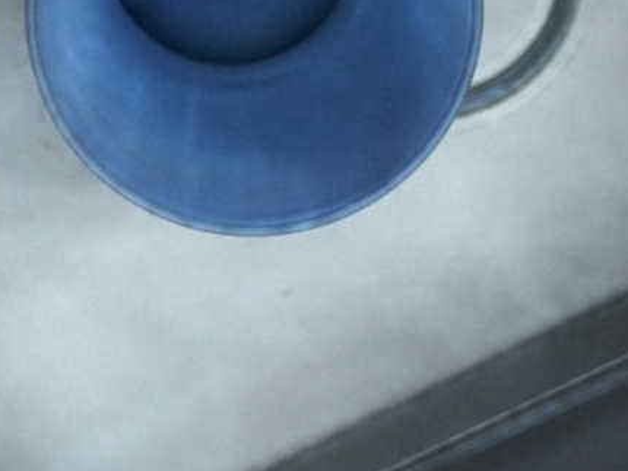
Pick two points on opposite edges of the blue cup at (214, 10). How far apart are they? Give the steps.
Real span ≈ 4.8 cm
Opposite edges: (25, 10), (483, 10)
Span in pixels = 483 - 25 = 458 px
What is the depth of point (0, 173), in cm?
25.0
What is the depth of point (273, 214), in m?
0.187
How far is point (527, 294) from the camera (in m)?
0.256
